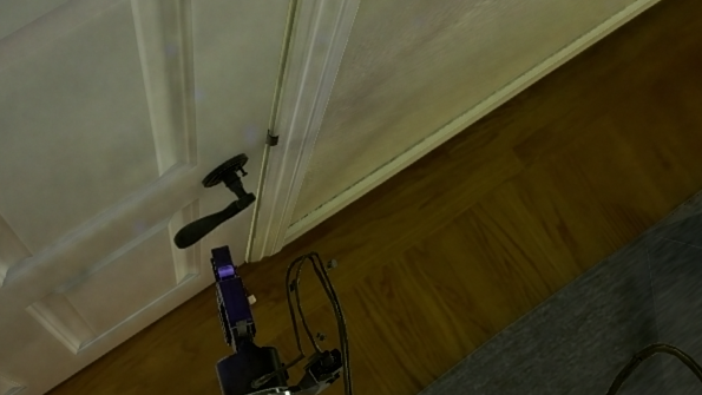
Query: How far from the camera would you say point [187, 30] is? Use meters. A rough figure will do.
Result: 1.0m
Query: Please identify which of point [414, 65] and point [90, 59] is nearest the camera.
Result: Point [90, 59]
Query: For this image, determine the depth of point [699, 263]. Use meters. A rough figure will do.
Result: 2.5m
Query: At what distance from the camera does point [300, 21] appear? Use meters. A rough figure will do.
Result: 1.1m
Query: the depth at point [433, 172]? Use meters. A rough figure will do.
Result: 2.5m
